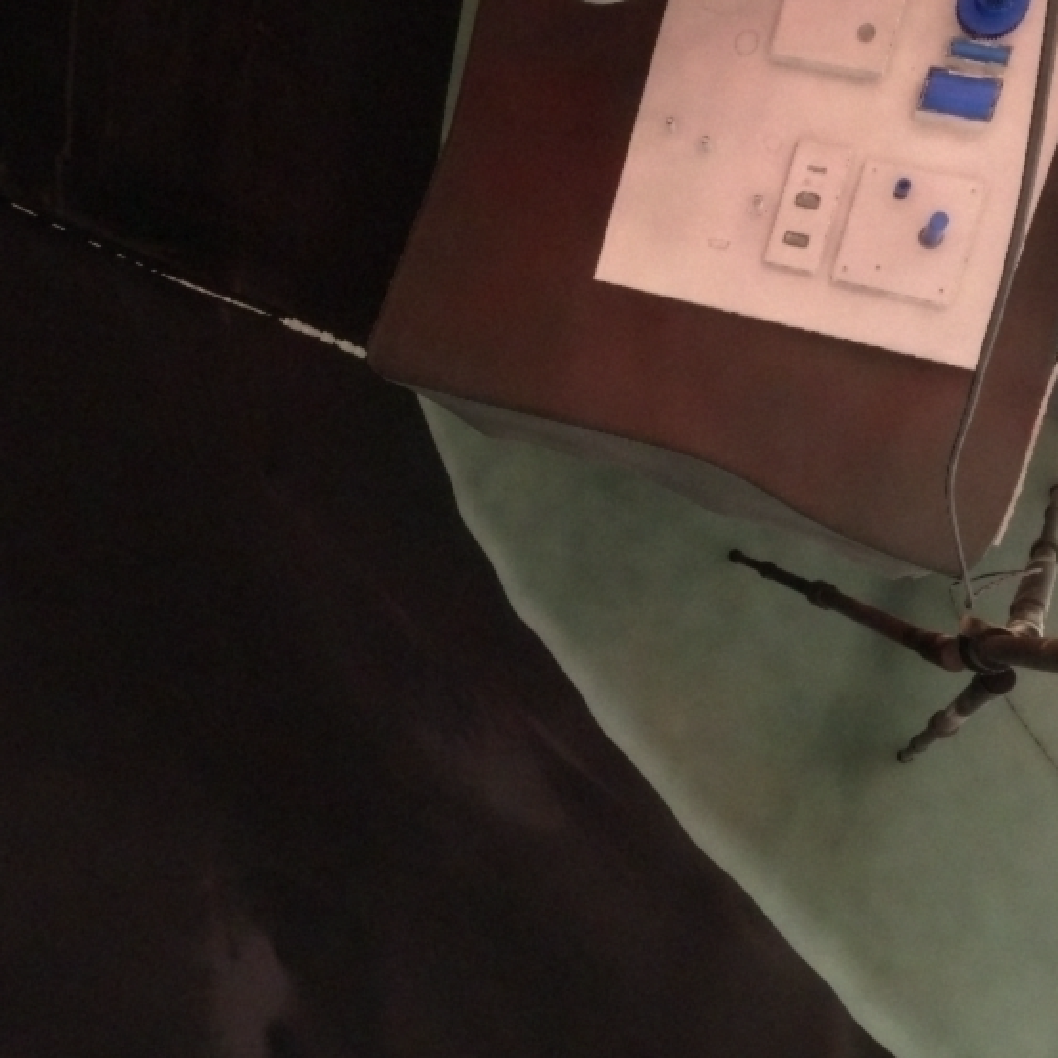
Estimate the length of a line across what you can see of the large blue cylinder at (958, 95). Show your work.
Actual size ≈ 5.9 cm
Edge pixels: (926, 90), (994, 101)
Size in the image = √((994 − 926)² + (101 − 90)²) = 69 px
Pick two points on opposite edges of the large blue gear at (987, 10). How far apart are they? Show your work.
Actual size ≈ 6.1 cm
Edge pixels: (955, 10), (1027, 10)
Size in the image = 1027 − 955 = 72 px
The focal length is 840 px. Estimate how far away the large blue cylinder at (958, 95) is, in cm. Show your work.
Depth = focal length × actual size / size in the image = 840 × 5.9 / 69 = 71.8 cm
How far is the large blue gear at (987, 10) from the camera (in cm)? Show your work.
Depth = focal length × actual size / size in the image = 840 × 6.1 / 72 = 71.2 cm
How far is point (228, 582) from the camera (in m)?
0.92
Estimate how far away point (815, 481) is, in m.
0.83
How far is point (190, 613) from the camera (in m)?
0.84
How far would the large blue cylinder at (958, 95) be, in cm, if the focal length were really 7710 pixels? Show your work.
Depth = focal length × actual size / size in the image = 7710 × 5.9 / 69 = 659.3 cm
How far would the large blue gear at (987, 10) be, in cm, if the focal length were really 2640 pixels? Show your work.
Depth = focal length × actual size / size in the image = 2640 × 6.1 / 72 = 223.7 cm
